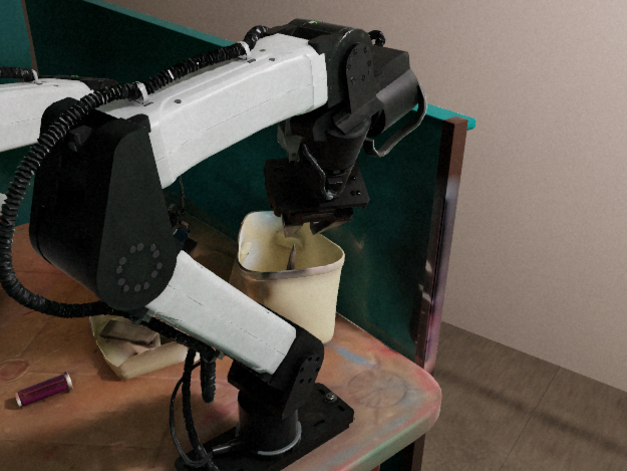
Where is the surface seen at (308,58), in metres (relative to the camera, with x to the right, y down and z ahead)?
(-0.004, -0.138, 0.511)

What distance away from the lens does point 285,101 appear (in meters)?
0.515

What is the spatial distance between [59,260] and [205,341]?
0.532 feet

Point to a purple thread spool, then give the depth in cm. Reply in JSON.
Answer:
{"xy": [27, 397], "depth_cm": 76.2}

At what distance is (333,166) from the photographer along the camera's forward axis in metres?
0.618

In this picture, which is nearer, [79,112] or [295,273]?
[79,112]

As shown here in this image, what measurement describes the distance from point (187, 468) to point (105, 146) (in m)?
0.403

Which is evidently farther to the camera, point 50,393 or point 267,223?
point 267,223

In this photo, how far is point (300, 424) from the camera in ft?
2.333

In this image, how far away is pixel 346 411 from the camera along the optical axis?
2.440 feet

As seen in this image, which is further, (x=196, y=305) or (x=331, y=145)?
(x=331, y=145)

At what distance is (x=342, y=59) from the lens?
1.765ft

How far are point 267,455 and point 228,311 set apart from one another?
0.202 meters

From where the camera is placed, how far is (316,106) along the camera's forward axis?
0.539m

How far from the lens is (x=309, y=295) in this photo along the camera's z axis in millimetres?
837

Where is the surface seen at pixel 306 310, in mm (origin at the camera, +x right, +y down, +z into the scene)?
(-9, 97, 844)

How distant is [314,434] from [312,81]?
38.9 centimetres

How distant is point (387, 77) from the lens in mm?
621
